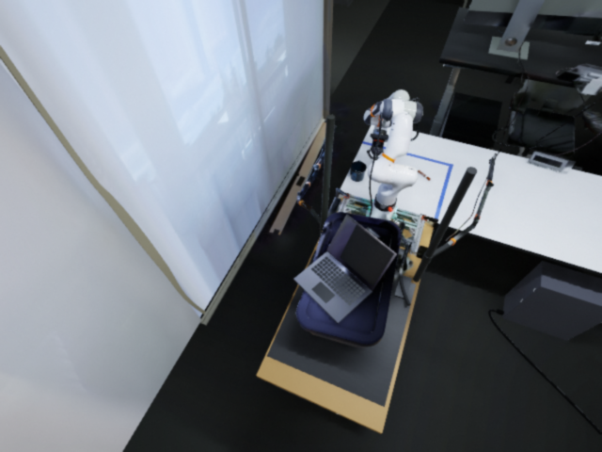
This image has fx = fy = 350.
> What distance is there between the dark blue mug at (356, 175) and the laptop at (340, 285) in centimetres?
88cm.
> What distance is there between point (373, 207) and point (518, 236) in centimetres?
86cm.
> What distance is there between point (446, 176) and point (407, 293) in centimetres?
92cm.
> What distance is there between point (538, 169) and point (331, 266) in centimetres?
164cm.
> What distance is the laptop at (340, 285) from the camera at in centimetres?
167cm.
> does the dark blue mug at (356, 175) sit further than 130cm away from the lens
Yes.
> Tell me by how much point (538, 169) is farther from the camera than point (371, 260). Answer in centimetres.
71cm.
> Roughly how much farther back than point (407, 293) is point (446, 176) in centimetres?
48cm.
